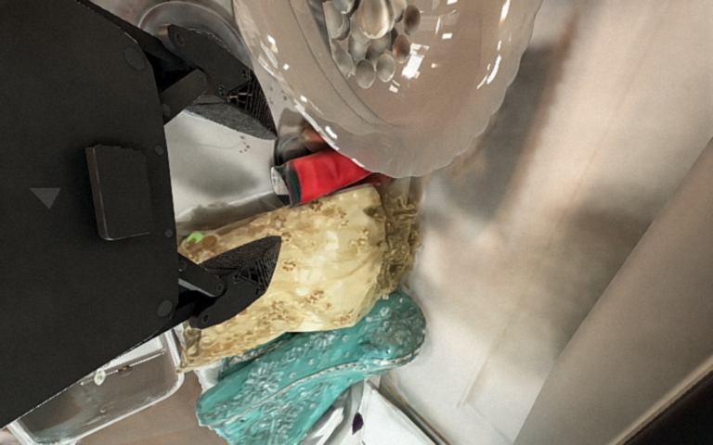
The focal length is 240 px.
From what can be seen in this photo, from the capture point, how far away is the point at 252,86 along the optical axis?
13.3 cm

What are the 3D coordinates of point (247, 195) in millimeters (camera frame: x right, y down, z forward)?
(-112, -28, 242)

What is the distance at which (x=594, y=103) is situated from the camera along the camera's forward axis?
0.737ft

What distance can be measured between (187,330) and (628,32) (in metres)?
0.483

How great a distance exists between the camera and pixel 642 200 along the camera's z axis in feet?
0.710

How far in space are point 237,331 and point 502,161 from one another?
36.9cm

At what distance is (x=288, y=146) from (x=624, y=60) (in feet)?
1.029

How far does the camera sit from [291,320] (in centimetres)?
30.0

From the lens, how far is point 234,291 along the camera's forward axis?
0.399ft

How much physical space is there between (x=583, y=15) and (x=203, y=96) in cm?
32.7

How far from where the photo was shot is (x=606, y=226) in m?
0.239

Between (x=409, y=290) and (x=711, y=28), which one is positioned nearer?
(x=711, y=28)

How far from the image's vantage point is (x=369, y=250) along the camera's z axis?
31.4 cm

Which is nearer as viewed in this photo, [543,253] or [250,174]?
[250,174]

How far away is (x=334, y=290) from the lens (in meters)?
0.304

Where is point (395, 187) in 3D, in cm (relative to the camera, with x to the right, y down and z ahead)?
(6.3, -5.7, 38.7)

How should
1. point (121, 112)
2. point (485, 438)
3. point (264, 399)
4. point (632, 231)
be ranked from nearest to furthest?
1. point (121, 112)
2. point (632, 231)
3. point (264, 399)
4. point (485, 438)

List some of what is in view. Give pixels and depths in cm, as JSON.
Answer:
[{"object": "red cylinder", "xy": [317, 178], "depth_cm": 23.5}]
